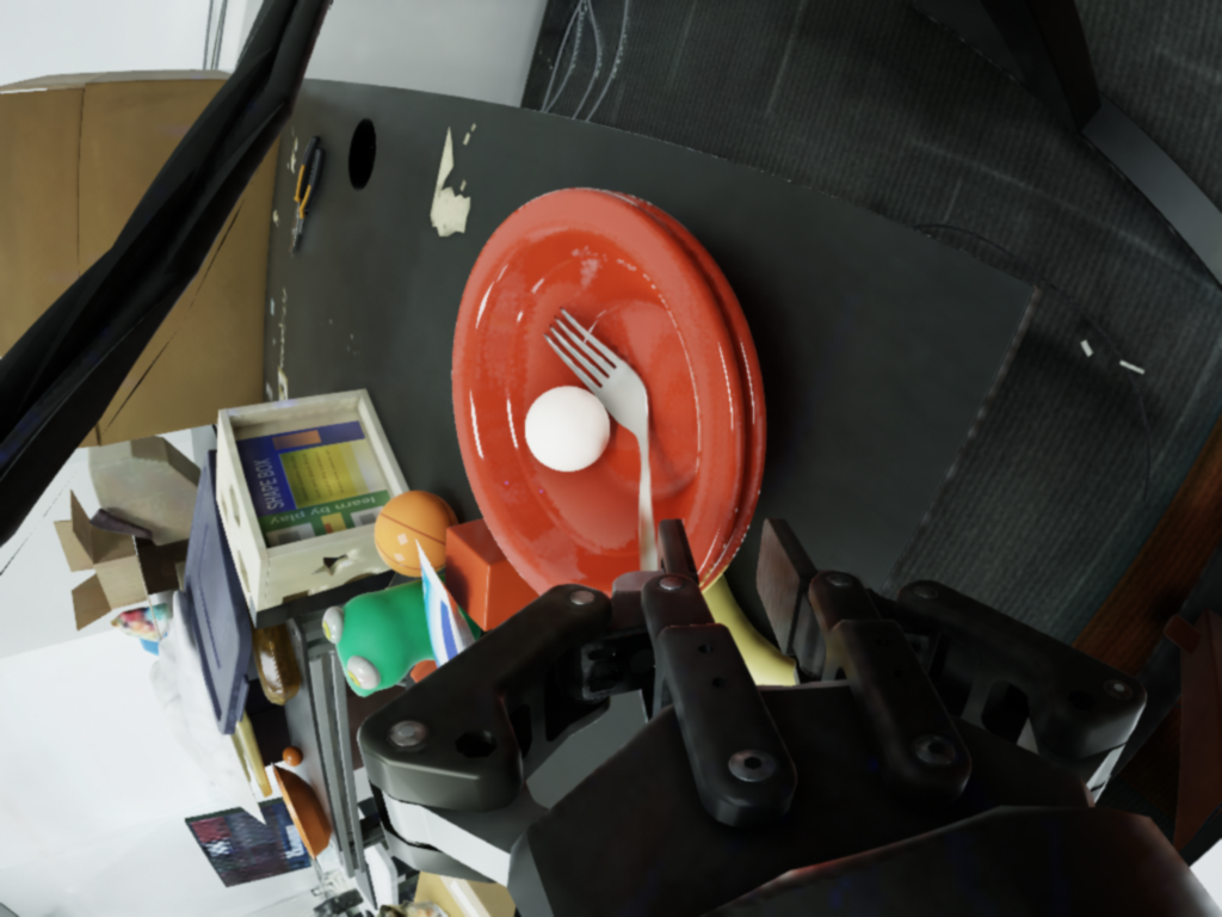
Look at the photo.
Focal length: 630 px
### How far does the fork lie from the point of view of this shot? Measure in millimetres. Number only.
278

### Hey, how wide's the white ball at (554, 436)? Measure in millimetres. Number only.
38

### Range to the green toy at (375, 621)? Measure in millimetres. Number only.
392

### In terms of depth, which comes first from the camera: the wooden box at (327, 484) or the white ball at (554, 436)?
white ball

